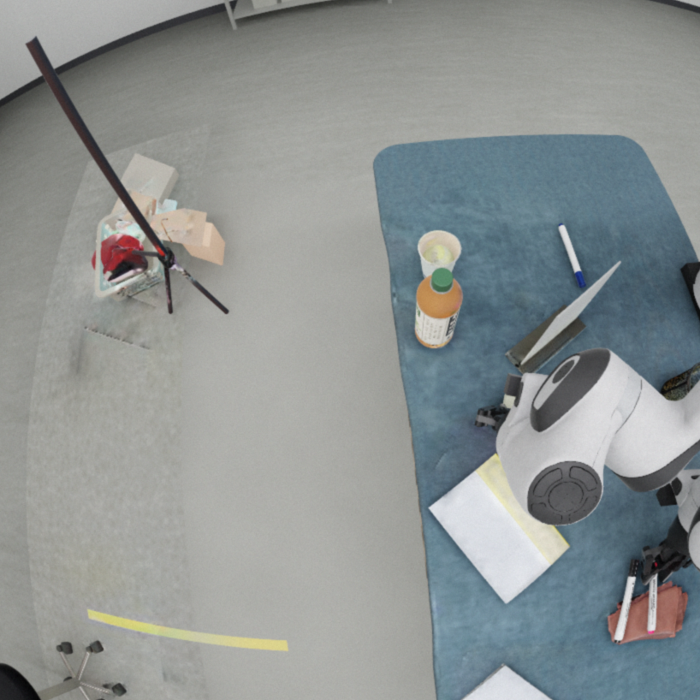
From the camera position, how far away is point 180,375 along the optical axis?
62.37 inches

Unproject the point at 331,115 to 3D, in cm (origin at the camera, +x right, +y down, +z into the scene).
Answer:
(-11.0, -121.6, 196.9)

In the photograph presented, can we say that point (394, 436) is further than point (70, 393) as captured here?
No

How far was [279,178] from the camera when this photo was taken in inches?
73.03

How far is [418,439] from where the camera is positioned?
676 mm

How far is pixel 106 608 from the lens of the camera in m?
1.298

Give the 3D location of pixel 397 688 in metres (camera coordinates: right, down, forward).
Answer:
(0.139, 1.156, 1.113)

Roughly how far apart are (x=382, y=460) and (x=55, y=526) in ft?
4.772

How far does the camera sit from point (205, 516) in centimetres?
139.2

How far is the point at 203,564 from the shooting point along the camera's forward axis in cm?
133.4

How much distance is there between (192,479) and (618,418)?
1.445 m

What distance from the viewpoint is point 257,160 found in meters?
1.918

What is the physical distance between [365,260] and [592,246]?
1009 mm

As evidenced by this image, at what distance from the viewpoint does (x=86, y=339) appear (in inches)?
67.07

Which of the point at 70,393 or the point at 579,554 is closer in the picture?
the point at 579,554

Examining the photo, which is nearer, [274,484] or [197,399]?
[274,484]

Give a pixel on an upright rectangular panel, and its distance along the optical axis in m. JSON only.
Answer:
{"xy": [539, 351], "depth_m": 0.693}

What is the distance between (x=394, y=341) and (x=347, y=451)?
1.411 feet

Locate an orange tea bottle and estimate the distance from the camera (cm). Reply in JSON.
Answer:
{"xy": [432, 312], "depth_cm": 58.3}
